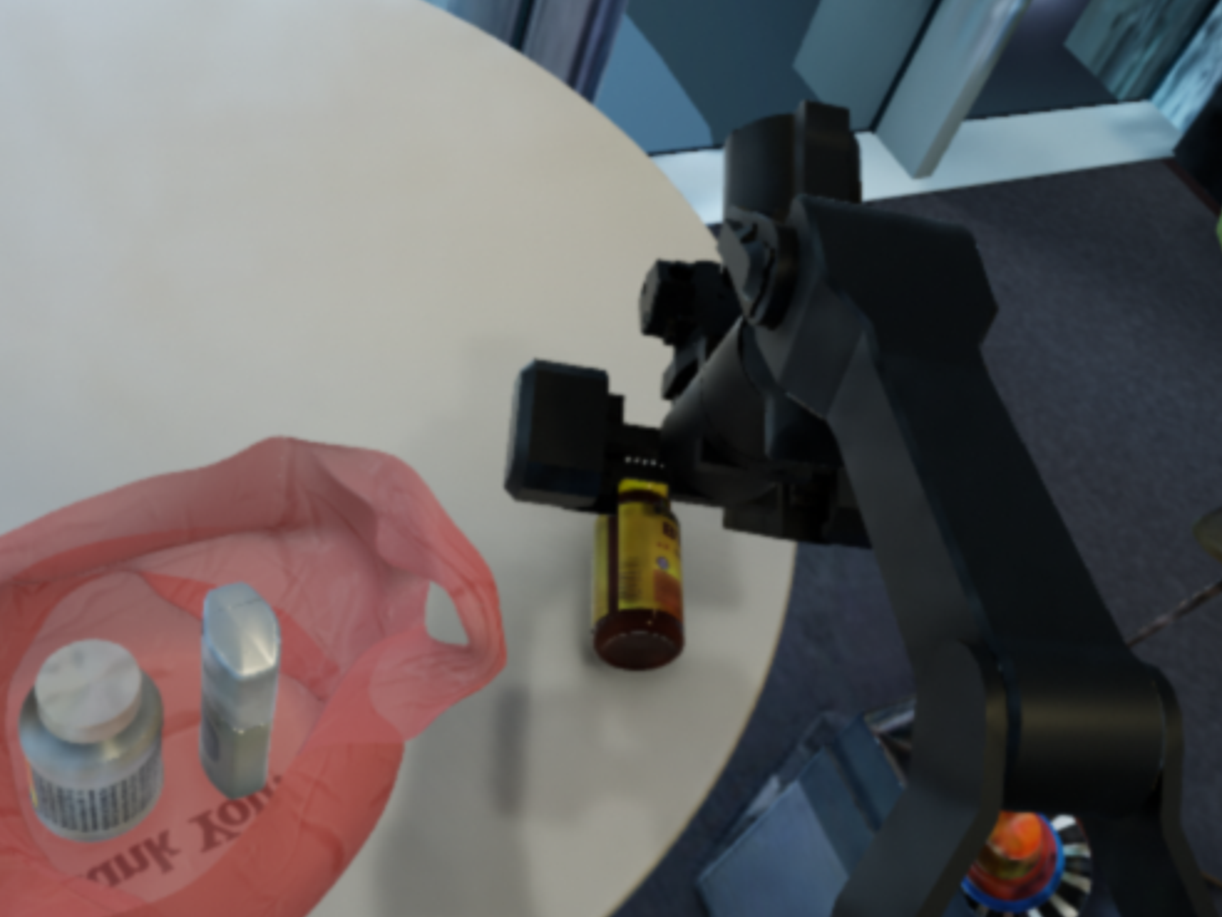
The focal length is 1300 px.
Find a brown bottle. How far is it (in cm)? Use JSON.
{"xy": [632, 642], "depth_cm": 68.4}
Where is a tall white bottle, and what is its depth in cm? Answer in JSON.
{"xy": [237, 756], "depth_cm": 56.9}
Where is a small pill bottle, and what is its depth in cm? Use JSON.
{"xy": [88, 789], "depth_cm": 53.6}
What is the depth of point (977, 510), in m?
0.331
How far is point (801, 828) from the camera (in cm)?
152.6
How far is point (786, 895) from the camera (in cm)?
157.1
